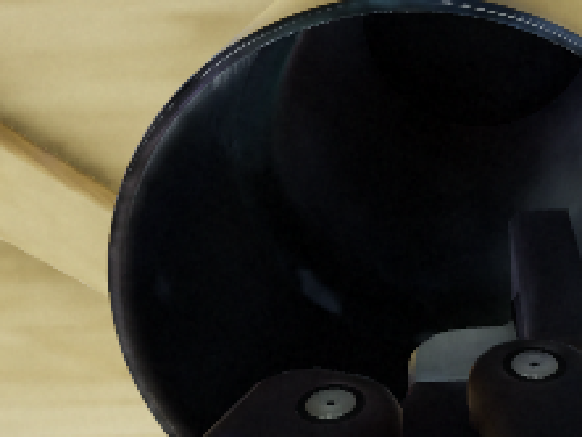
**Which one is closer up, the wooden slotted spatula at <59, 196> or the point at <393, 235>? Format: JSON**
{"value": "point at <393, 235>"}

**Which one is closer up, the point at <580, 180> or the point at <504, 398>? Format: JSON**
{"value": "point at <504, 398>"}

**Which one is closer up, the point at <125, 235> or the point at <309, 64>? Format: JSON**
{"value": "point at <125, 235>"}

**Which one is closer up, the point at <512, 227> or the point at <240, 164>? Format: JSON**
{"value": "point at <512, 227>"}

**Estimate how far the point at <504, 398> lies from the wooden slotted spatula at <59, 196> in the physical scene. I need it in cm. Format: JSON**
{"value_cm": 20.1}

